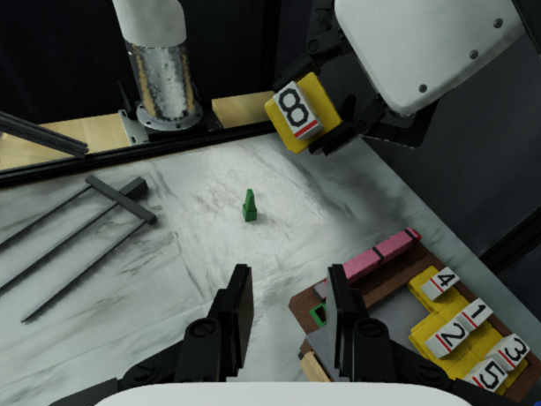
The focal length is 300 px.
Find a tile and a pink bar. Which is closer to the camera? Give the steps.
Tile: at (296, 120), depth ≈ 23.0 cm
Pink bar: at (359, 263), depth ≈ 35.5 cm
Comparison: 23.0 < 35.5
Closer to the camera: tile
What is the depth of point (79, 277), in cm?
40.5
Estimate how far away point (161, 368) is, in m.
0.10
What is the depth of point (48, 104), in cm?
65.3
